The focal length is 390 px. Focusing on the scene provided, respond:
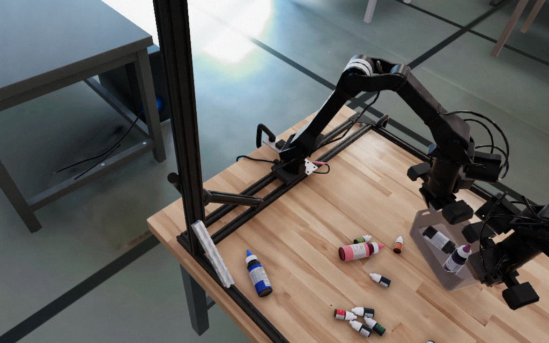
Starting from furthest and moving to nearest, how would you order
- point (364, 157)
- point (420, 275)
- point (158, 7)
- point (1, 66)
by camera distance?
point (1, 66) → point (364, 157) → point (420, 275) → point (158, 7)

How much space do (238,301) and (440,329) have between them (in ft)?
1.494

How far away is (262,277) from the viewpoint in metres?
0.876

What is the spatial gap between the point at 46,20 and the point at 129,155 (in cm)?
68.1

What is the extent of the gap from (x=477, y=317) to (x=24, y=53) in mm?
1707

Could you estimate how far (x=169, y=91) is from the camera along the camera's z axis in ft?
1.912

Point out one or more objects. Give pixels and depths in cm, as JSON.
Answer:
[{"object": "pink food coloring bottle", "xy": [361, 248], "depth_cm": 95.0}, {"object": "black food coloring bottle", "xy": [446, 246], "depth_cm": 97.1}, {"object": "blue food coloring bottle", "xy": [260, 281], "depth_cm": 86.9}]

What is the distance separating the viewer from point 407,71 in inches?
30.72

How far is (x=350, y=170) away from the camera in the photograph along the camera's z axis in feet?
3.862

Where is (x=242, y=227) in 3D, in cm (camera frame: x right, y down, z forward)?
(-8.4, 14.6, 100.5)

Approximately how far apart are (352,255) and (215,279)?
33.4cm

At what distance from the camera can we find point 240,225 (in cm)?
100.1

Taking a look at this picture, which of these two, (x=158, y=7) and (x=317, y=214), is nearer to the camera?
(x=158, y=7)

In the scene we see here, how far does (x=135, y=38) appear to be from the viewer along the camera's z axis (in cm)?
159.6

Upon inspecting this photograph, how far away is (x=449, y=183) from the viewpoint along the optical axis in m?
0.889

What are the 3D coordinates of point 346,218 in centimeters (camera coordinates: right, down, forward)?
(19.6, 12.9, 105.1)

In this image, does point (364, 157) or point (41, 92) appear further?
point (41, 92)

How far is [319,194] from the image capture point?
1103 mm
